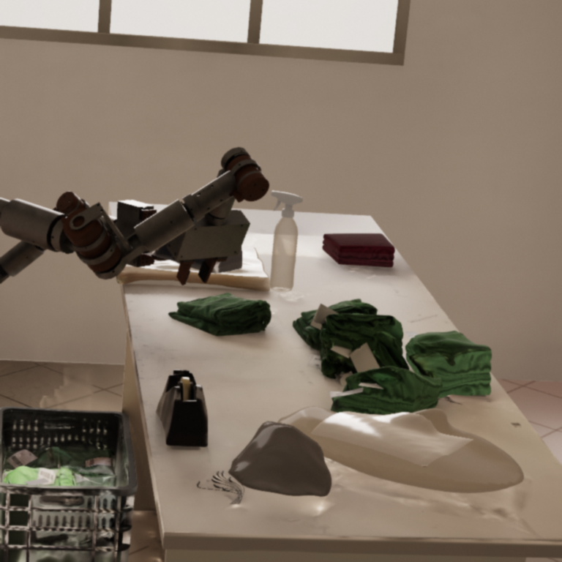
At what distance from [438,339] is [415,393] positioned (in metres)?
0.298

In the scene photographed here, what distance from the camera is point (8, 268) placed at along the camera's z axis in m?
4.038

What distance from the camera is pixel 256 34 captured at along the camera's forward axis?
18.233ft

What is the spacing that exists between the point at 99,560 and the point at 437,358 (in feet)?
3.845

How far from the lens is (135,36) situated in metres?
5.503

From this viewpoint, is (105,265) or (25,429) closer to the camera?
(105,265)

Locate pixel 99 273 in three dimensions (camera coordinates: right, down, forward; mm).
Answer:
(-337, -14, 3087)

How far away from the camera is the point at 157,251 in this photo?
3.846 meters

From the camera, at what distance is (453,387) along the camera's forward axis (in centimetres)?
344.5

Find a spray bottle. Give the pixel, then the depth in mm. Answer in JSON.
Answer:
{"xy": [285, 229], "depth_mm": 4011}

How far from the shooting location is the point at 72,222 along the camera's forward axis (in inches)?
118.55

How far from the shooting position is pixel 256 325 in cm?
372.1

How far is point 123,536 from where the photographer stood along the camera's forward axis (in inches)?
163.01

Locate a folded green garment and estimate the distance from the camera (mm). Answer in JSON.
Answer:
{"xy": [439, 347], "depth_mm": 3447}

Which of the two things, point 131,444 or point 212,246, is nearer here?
point 212,246

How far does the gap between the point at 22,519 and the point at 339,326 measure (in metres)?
1.069

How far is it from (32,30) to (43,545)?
79.50 inches

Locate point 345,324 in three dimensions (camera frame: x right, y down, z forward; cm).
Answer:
(13.6, 9.2, 349.0)

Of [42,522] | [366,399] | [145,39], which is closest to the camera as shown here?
[366,399]

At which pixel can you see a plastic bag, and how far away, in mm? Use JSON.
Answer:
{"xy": [418, 434], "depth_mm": 3063}
